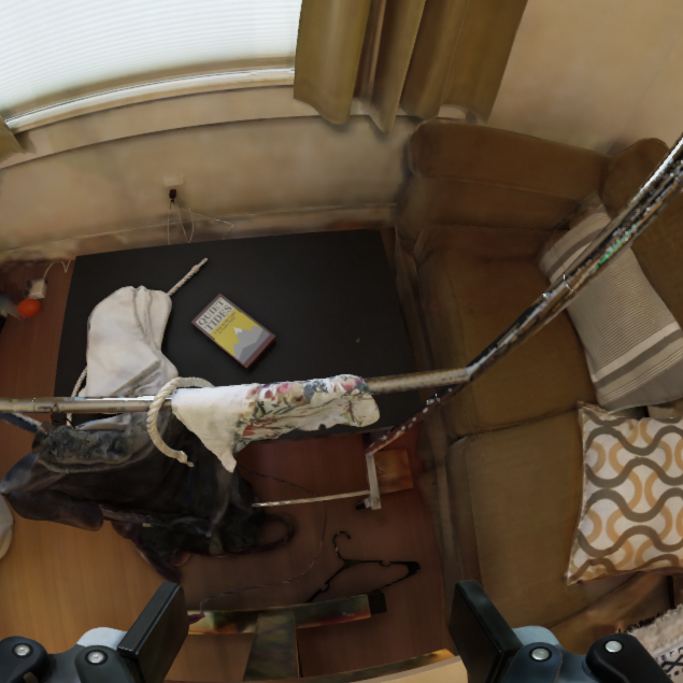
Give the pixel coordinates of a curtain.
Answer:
(413, 18)

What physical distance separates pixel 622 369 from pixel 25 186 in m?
2.020

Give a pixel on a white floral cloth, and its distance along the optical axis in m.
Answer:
[313, 403], 0.483 m

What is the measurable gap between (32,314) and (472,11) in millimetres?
1862

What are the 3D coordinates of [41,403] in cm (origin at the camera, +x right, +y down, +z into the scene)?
(-39.1, 9.0, 41.5)

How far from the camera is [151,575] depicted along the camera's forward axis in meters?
1.043

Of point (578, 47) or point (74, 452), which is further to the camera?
point (578, 47)

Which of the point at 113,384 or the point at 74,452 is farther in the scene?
the point at 113,384

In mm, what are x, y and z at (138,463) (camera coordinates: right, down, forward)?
(-318, 198, 554)

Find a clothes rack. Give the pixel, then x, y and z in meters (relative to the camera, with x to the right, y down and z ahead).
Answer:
(559,296), at (0.196, -0.037, 0.318)

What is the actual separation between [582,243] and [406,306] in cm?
62.7

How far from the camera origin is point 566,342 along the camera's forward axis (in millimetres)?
1059

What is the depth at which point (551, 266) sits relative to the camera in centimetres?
111.7

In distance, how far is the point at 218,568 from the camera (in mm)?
1093

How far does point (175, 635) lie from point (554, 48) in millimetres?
1532

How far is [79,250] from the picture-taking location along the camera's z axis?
1395 millimetres

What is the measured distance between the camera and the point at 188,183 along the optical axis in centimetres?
127.2

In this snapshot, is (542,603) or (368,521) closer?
(542,603)

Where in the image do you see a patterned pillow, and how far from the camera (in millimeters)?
[636,501], 702 millimeters

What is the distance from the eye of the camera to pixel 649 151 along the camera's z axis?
2.881 ft

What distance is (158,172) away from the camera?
1189 millimetres
